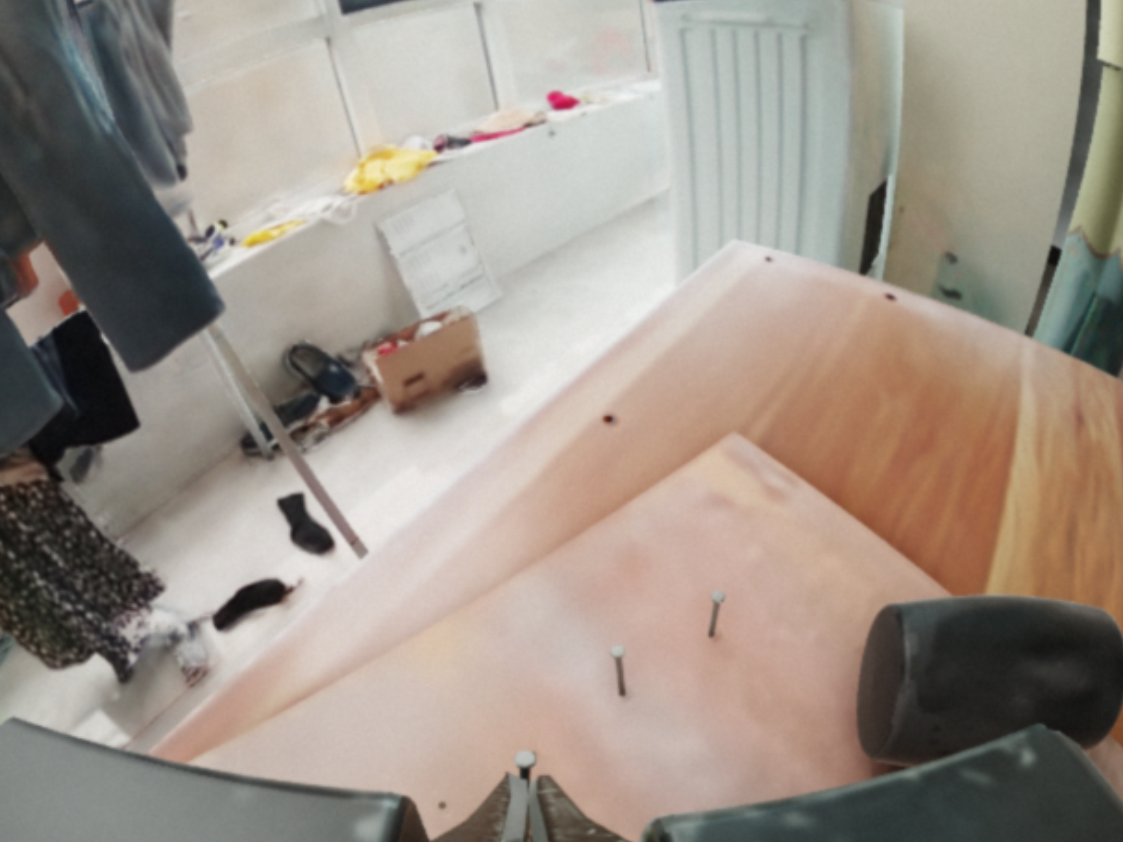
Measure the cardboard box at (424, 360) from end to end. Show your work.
Actual span ~ 30.2 cm
Edges: (375, 381), (480, 338)
Span in pixels = sqrt((480 - 375)**2 + (381 - 338)**2) = 113 px
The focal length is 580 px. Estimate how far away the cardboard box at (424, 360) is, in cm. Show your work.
Distance = focal length * actual span / span in pixels = 580 * 30.2 / 113 = 155.0 cm
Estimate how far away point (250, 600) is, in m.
1.118
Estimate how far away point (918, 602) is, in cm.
13.4
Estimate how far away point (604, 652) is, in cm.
19.0
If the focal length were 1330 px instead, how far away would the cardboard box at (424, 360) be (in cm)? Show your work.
Distance = focal length * actual span / span in pixels = 1330 * 30.2 / 113 = 355.5 cm
